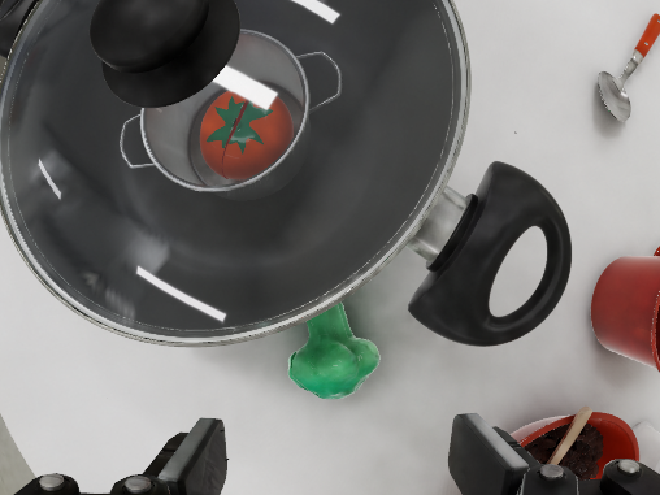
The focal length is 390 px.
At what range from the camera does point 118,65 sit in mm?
105

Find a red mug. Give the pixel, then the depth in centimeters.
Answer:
[641, 316], 19.2 centimeters

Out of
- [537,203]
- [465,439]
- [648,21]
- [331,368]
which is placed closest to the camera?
[465,439]

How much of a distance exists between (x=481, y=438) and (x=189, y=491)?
0.235 feet

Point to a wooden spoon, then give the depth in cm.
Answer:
(556, 457), 21.3 cm

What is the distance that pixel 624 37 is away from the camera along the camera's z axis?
0.834 ft

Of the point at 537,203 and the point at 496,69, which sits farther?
the point at 496,69

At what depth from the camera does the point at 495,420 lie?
0.257 meters

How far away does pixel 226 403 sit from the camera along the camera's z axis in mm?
260

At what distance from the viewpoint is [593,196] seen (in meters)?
0.255

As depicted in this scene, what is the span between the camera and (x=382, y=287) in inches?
10.18

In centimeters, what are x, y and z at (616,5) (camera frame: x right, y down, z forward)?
(28.4, -23.8, 25.4)

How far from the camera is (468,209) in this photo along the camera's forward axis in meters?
0.157

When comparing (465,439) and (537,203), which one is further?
(537,203)

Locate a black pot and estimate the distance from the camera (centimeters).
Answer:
(459,279), 15.2 centimeters

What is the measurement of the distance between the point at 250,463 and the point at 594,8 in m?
0.498

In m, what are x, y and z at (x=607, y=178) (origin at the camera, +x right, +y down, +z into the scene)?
(0.225, -0.056, 0.255)

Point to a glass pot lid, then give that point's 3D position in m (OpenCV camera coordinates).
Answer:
(137, 209), at (-0.073, -0.014, 0.133)

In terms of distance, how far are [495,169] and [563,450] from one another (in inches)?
7.90

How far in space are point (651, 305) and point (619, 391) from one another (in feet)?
0.404

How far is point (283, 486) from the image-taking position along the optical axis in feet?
0.852
